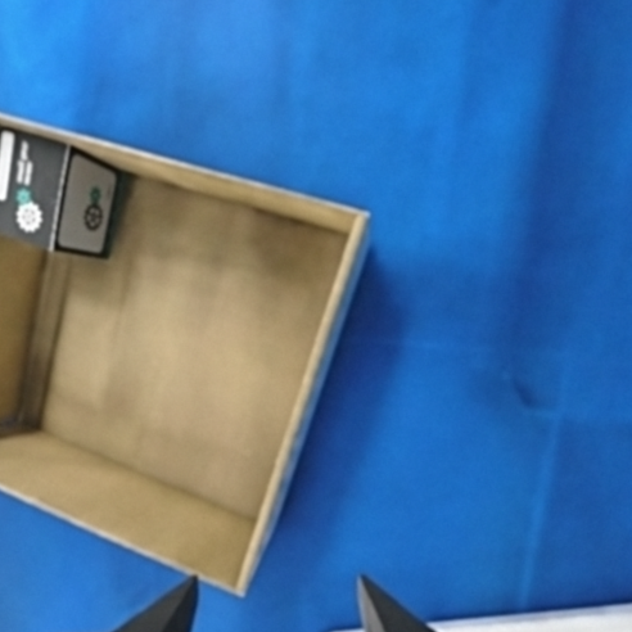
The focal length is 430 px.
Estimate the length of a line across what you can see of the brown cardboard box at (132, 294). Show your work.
Real span ≈ 21.6 cm
Opposite edges: (72, 522), (169, 159)
Span in pixels = √((169 − 72)² + (522 − 159)²) = 376 px
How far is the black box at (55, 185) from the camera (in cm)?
23.3
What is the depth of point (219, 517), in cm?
29.3
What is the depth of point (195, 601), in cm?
18.4
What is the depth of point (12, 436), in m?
0.314
